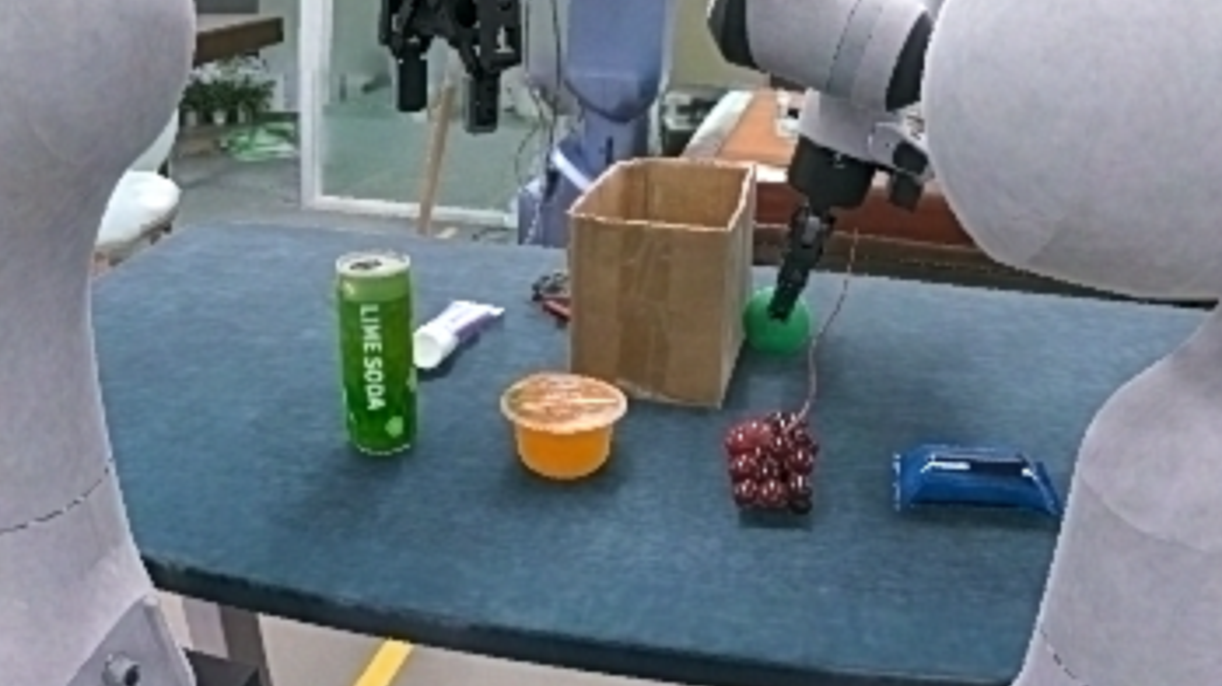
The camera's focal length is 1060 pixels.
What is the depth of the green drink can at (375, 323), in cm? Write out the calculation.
Physical span ≈ 15.1 cm
Endpoints: (372, 252), (381, 454)
Span in the image = sqrt((381 - 372)^2 + (454 - 252)^2) = 202 px
Depth = focal length * physical span / span in the image = 1060 * 15.1 / 202 = 79.2 cm
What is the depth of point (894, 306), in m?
1.145
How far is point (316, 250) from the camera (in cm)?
120.4
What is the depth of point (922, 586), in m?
0.654
